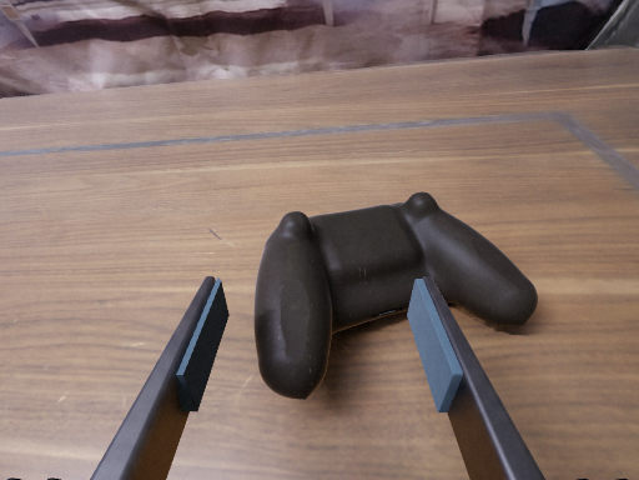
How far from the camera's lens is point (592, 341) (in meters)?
0.179

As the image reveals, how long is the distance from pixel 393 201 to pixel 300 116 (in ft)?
0.788

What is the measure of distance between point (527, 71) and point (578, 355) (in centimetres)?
50.0

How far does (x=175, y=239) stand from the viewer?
282mm

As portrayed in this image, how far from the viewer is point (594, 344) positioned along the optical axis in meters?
0.178

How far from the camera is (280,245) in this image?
0.561ft

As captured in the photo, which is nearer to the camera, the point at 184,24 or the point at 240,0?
the point at 240,0

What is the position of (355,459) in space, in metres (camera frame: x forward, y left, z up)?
(0.150, -0.017, -0.106)

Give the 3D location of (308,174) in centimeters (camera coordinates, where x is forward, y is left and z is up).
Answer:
(33.9, 1.2, 7.2)

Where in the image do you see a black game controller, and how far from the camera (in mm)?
(412, 238), 200 mm

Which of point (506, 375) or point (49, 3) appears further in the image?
point (49, 3)

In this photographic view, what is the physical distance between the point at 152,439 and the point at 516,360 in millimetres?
183

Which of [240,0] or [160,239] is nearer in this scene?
[160,239]

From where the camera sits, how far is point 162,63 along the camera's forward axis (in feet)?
2.015

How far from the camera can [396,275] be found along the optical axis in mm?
191

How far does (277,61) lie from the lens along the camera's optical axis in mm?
589

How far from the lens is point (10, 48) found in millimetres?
634

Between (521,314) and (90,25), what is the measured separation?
2.666ft
